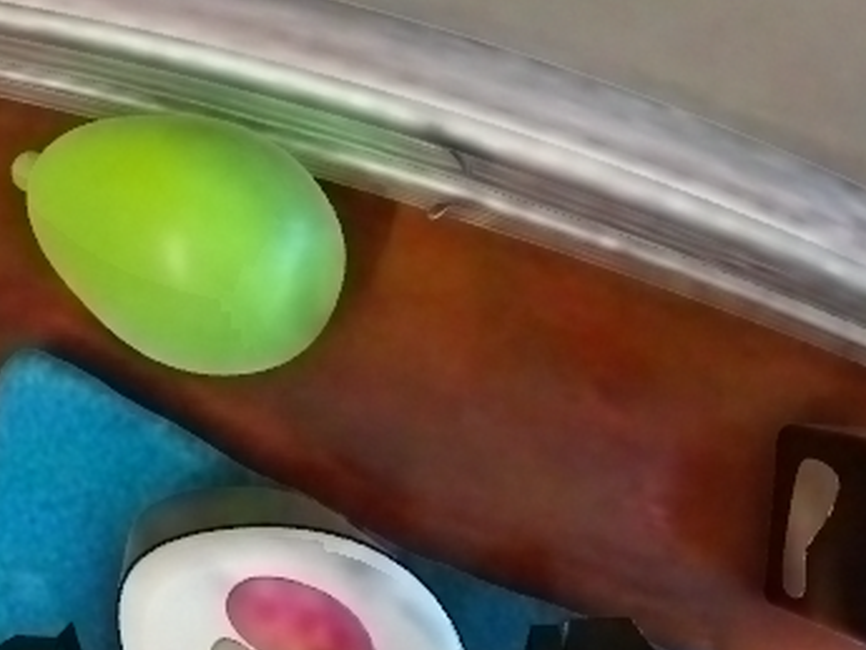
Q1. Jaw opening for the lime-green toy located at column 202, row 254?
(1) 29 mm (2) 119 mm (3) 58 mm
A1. (1)

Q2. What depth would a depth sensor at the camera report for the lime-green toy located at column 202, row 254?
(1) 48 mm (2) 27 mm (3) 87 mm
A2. (3)

